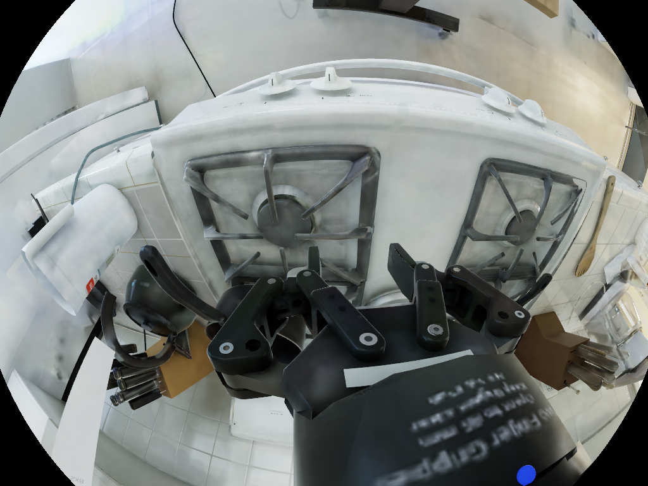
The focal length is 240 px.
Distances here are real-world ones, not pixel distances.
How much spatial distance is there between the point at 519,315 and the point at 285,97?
329 millimetres

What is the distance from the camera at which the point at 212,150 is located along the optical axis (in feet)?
0.91

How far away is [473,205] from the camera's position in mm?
291

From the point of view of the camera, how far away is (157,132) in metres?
0.26

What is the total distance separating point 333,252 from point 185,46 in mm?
1322

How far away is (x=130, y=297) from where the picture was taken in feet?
1.18

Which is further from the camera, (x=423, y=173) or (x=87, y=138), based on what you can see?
(x=87, y=138)

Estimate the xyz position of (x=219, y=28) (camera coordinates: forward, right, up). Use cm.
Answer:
(74.7, -50.3, 103.9)

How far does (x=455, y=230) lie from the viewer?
0.33 m

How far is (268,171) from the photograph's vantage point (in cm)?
26.5

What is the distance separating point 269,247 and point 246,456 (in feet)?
1.84

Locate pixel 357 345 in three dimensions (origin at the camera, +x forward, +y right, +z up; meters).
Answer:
(0.072, 0.011, -0.033)

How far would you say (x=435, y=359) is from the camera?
6.6 centimetres

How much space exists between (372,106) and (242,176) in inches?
7.84

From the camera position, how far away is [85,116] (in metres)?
0.53

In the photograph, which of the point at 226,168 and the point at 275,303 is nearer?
the point at 275,303

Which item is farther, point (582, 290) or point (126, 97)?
point (126, 97)
